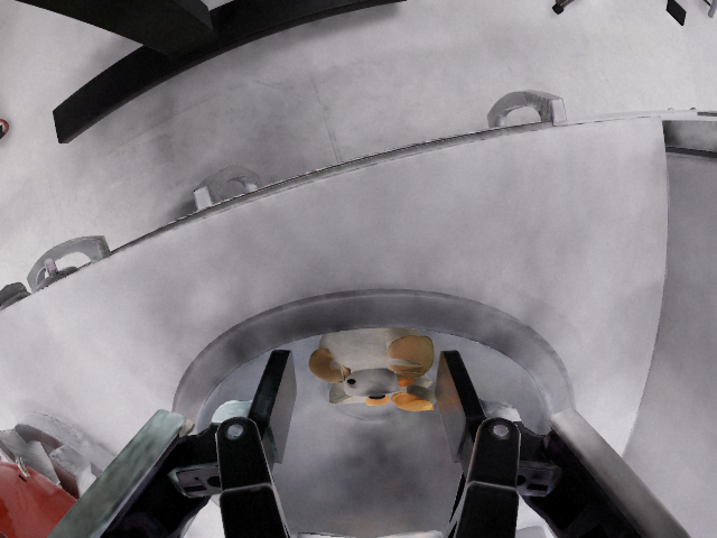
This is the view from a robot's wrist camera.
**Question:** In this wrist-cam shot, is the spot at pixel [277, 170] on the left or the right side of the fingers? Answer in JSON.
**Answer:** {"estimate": "left"}

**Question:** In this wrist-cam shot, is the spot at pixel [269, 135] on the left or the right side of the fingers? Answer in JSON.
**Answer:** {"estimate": "left"}

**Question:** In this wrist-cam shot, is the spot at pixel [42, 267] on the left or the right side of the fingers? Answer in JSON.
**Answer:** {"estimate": "left"}

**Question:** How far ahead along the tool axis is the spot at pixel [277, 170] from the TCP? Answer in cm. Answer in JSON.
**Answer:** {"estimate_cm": 40.9}

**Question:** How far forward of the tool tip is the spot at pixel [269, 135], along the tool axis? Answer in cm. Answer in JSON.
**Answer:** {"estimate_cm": 41.1}

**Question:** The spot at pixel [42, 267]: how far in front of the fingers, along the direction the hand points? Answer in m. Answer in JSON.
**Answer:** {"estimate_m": 0.090}

